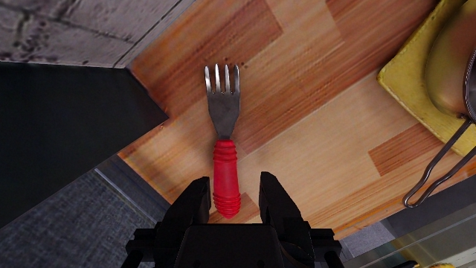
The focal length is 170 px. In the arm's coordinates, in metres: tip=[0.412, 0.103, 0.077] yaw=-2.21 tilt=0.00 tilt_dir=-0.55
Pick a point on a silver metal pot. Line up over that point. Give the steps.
Silver metal pot: pixel (443, 62)
Spot straight below the gripper: (235, 178)
Error right in the picture ≈ 0.131 m
Error up in the picture ≈ 0.089 m
Picture right, in the arm's axes = (cos(yaw), sin(yaw)) = (cos(-2.21), sin(-2.21)) = (-0.597, -0.803)
Picture up, in the arm's axes = (-sin(yaw), cos(yaw)) = (0.803, -0.597)
Move = error right × picture right + error up × picture up = 0.131 × (-0.597, -0.803) + 0.089 × (0.803, -0.597) = (-0.007, -0.158) m
Goal = tip + move = (0.412, 0.103) + (-0.007, -0.158) = (0.405, -0.055) m
Length of the move = √((-0.007)² + (-0.158)²) = 0.158 m
Already lined up (within 0.02 m)? 0.158 ≥ 0.02, so no
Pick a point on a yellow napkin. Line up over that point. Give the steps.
Yellow napkin: pixel (410, 77)
Spot straight below the gripper: (235, 178)
Error right in the picture ≈ 0.127 m
Error up in the picture ≈ 0.079 m
Picture right, in the arm's axes = (cos(yaw), sin(yaw)) = (cos(-2.21), sin(-2.21)) = (-0.597, -0.803)
Picture up, in the arm's axes = (-sin(yaw), cos(yaw)) = (0.803, -0.597)
Move = error right × picture right + error up × picture up = 0.127 × (-0.597, -0.803) + 0.079 × (0.803, -0.597) = (-0.012, -0.149) m
Goal = tip + move = (0.412, 0.103) + (-0.012, -0.149) = (0.400, -0.046) m
Length of the move = √((-0.012)² + (-0.149)²) = 0.149 m
Already lined up (within 0.02 m)? 0.149 ≥ 0.02, so no
